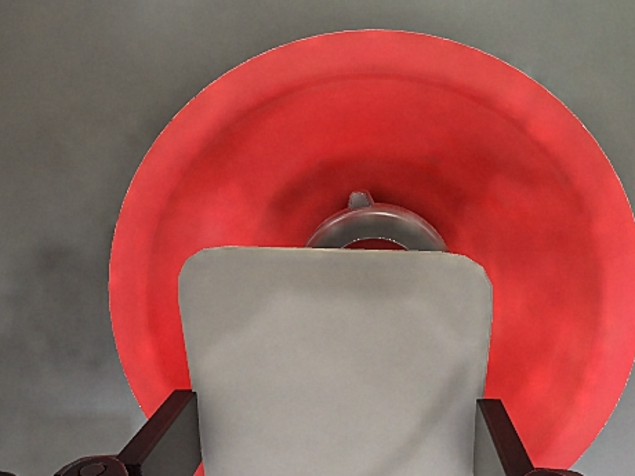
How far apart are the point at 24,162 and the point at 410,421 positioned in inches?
7.75

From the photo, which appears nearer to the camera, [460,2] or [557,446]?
[557,446]

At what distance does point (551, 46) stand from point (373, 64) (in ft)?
0.287

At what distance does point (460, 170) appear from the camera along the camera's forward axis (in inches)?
8.26

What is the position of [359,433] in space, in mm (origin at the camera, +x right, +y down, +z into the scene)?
(12, 54, 146)

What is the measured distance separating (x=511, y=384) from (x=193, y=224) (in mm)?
137

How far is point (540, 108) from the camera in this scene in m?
0.163

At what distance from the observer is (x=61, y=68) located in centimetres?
23.4

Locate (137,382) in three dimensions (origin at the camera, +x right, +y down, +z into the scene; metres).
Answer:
(-0.063, 0.051, 0.194)

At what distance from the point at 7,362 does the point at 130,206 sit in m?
0.131

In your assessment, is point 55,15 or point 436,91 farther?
point 55,15

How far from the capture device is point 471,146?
19.7cm

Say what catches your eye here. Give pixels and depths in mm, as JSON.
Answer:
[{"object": "metal locking ring", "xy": [365, 224], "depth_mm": 208}]

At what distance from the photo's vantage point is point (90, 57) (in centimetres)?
23.2

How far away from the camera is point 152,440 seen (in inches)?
4.89

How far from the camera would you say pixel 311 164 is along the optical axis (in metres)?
0.220

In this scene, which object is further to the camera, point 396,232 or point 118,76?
point 118,76

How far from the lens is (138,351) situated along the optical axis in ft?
0.629
